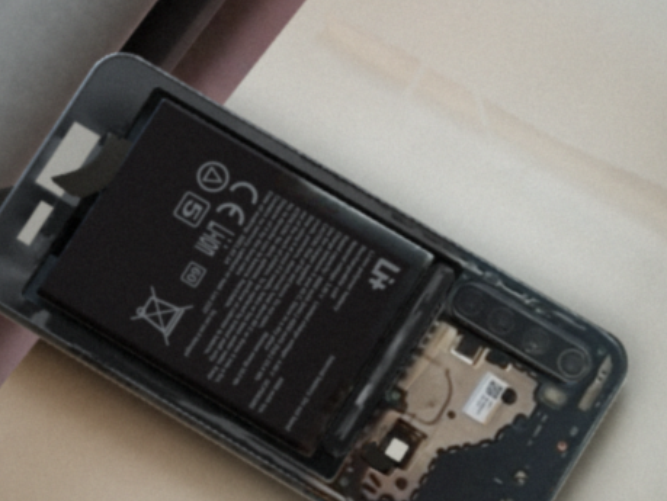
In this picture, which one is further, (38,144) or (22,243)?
(38,144)

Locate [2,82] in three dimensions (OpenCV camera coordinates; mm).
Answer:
(-135, -69, 1477)

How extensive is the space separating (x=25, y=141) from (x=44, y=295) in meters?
0.594

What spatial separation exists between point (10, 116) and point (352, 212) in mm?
588

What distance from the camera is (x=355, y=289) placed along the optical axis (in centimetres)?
90.6

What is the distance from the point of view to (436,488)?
89.3 centimetres

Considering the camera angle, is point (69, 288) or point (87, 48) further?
point (87, 48)

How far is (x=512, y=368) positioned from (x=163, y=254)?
92 millimetres

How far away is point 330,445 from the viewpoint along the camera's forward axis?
0.895 meters

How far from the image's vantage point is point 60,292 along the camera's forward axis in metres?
0.904

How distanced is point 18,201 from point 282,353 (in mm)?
77

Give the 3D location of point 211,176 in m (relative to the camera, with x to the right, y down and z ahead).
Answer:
(-0.031, -0.019, 0.913)

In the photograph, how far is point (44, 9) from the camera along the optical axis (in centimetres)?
148.4

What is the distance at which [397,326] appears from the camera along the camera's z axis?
904 millimetres

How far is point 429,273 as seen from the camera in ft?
2.979

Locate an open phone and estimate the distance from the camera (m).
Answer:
(227, 318), 0.903 m

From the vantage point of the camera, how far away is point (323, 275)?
0.907 m

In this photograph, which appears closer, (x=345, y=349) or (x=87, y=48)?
(x=345, y=349)
